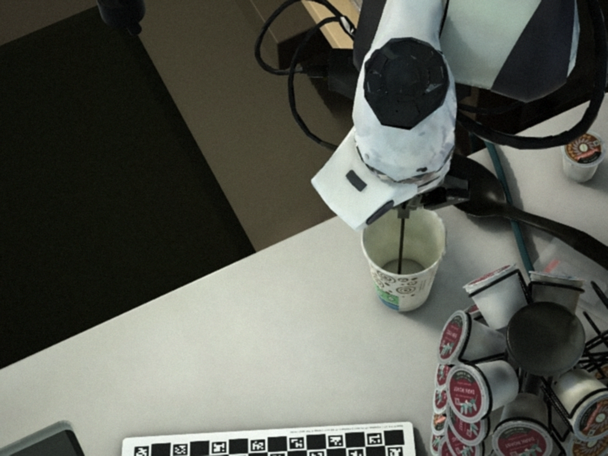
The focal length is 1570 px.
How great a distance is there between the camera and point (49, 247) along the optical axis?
2.711 metres

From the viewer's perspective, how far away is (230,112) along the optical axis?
9.335ft

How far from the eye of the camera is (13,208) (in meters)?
2.751

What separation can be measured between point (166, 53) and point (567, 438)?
68.24 inches

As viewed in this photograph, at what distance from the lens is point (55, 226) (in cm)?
273.1

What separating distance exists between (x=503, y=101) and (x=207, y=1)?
30.13 inches

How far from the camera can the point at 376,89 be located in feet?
4.097

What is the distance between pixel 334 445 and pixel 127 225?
119.7 centimetres

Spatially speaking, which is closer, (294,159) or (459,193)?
(459,193)

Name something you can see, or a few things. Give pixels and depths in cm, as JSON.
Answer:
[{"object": "black spoon", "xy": [488, 205], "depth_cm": 173.0}, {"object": "coffee pod carousel rack", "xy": [541, 327], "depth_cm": 129.5}]

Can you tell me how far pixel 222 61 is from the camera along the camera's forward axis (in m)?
2.899

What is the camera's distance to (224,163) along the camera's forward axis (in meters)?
2.794

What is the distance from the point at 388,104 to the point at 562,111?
147.2 centimetres

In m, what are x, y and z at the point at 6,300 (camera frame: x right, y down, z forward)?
(-0.506, 0.123, 2.666)

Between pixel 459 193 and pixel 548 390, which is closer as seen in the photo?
pixel 548 390

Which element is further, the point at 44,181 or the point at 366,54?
the point at 44,181

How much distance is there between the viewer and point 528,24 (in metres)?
1.285

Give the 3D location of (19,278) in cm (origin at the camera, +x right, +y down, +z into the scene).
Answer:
(-48.8, 8.6, 268.5)
